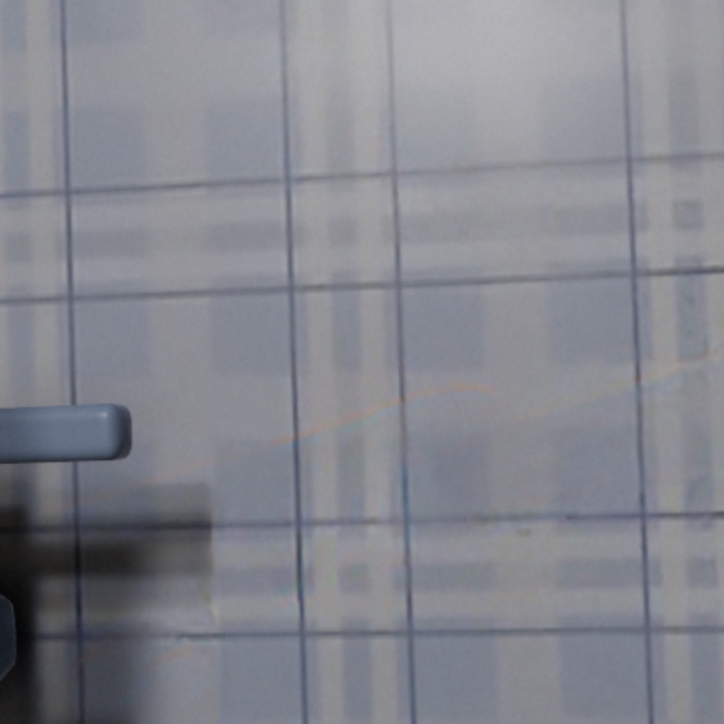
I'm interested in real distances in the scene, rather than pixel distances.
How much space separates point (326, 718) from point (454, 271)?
2.75 inches

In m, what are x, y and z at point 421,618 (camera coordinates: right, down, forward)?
(0.009, 0.038, 0.184)

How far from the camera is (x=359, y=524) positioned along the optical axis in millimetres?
186

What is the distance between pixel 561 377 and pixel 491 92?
4.4 centimetres

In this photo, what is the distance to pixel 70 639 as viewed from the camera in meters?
0.192

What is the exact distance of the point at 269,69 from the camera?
19.1cm

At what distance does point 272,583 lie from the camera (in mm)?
188

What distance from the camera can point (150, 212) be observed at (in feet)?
0.634

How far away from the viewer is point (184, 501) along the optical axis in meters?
0.190

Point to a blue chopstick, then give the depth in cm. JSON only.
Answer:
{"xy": [39, 424], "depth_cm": 15.6}

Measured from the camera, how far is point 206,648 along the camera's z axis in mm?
189

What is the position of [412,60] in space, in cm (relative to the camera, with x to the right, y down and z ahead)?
(0.8, -4.5, 18.8)

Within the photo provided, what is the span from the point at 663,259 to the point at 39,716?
11.8cm

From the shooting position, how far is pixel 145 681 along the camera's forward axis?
0.190 m
